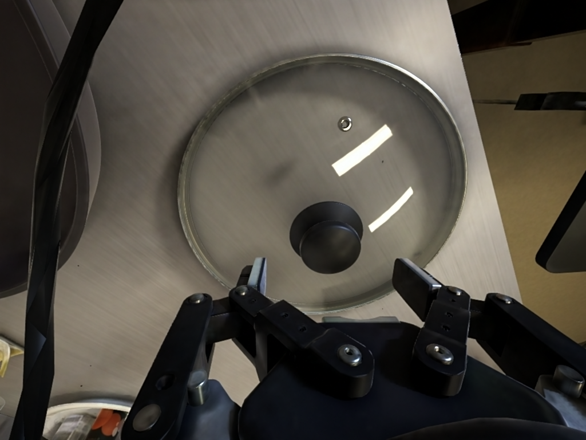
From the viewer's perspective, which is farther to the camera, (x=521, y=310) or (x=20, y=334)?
(x=20, y=334)

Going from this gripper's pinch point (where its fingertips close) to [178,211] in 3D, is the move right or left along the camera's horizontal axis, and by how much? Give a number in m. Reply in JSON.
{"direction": "left", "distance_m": 0.129}

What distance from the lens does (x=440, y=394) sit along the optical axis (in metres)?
0.061

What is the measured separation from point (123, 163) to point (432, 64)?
9.54 inches

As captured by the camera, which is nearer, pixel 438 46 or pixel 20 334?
pixel 438 46

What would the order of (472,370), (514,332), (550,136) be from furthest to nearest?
1. (550,136)
2. (514,332)
3. (472,370)

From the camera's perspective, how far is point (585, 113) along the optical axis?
3.457 ft

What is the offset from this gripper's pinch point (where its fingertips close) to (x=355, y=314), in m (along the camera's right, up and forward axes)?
(0.054, -0.087, 0.123)

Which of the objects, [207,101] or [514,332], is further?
[207,101]

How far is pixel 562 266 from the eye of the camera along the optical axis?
0.950 ft

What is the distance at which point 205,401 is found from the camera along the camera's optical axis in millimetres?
65

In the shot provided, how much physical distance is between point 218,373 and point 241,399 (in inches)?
3.42

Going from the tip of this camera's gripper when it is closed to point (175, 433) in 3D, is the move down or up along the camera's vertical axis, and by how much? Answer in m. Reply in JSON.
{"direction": "down", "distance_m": 0.019}

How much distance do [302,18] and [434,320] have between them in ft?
0.588

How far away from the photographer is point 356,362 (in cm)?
6.1

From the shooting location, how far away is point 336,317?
93 mm

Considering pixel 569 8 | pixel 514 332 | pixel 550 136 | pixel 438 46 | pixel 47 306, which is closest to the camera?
pixel 47 306

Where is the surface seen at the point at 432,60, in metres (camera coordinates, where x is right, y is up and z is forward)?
(0.096, 0.109, 0.158)

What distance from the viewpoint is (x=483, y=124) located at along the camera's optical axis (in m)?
1.065

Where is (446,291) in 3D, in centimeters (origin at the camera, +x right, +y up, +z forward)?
(7.3, -3.4, 11.0)

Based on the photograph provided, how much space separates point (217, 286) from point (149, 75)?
0.659 ft

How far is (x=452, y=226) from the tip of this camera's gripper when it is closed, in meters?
0.134

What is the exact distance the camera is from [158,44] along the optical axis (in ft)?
0.488

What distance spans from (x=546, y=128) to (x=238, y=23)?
1.571 meters

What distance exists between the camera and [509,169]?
3.873 ft

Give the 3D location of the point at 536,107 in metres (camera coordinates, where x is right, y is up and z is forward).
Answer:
(0.272, 0.125, 0.258)
